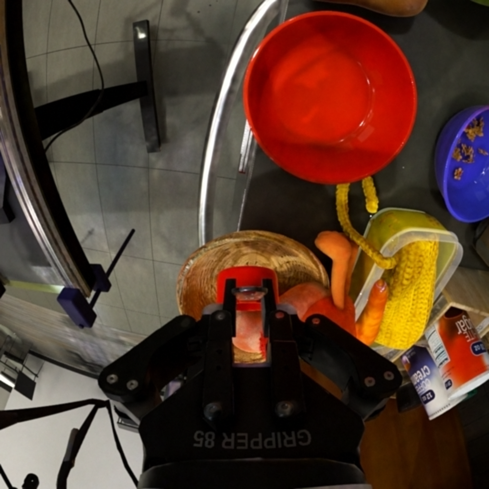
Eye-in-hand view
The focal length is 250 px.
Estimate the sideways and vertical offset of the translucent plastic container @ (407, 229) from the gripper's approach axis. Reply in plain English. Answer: Aligning the claw with the translucent plastic container @ (407, 229) in the tool frame takes 15 cm right and 3 cm up.
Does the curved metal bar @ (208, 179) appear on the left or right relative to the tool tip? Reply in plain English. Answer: From what I can see, left.
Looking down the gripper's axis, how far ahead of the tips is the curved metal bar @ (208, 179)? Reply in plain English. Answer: The curved metal bar @ (208, 179): 19 cm.
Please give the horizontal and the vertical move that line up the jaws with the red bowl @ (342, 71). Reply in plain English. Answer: Translate 8 cm right and 17 cm up.
